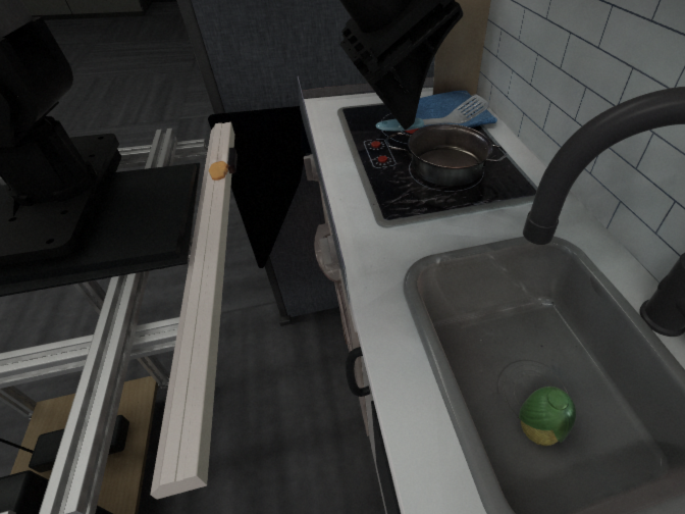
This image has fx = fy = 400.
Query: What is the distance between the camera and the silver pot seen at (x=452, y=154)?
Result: 48.8 centimeters
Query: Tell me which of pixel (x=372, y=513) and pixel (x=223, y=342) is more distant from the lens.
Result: Pixel (x=223, y=342)
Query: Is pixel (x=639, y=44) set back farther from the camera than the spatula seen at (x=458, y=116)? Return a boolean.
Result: False
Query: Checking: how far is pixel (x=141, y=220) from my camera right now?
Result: 42.9 centimeters
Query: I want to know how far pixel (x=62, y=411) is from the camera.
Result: 93.4 centimeters
